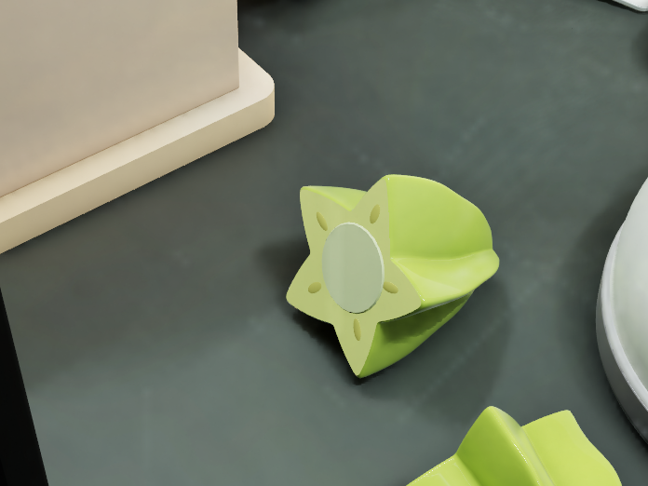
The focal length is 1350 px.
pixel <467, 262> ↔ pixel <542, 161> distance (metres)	0.07
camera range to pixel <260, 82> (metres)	0.40
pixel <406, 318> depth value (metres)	0.33
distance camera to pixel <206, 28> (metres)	0.38
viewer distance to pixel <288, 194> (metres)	0.39
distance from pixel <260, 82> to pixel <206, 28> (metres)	0.03
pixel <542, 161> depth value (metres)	0.40
